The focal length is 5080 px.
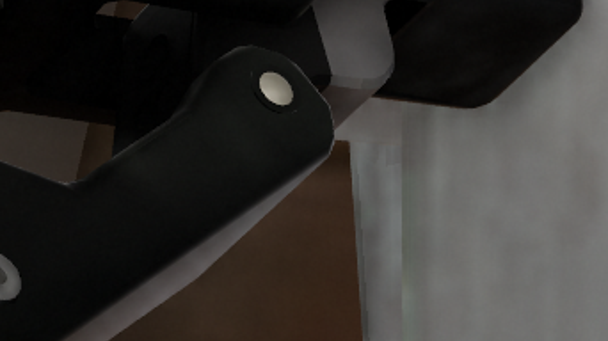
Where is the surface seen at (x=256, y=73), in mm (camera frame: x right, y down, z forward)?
(-5, -10, 502)

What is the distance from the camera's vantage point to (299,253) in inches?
74.07

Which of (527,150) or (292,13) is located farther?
(527,150)

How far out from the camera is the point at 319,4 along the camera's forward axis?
1.712 ft

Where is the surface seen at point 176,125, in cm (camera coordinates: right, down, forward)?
(-1.2, -0.4, 49.2)

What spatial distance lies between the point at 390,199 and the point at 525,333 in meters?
0.12

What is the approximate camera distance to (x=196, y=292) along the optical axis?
1875mm

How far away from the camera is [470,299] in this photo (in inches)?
23.91

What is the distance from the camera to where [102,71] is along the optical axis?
52.5 cm

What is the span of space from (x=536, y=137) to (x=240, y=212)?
0.283 ft

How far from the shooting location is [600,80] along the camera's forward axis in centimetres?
56.0

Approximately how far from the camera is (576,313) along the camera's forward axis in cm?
60.7

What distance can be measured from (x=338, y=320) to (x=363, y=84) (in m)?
1.35

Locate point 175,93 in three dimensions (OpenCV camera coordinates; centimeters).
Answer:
(-1.3, -0.8, 50.8)

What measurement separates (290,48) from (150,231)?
40mm

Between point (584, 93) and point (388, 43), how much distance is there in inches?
1.74

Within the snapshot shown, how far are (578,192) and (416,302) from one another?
0.124 ft

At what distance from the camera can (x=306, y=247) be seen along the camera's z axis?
74.11 inches

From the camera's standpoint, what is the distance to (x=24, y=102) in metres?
0.52
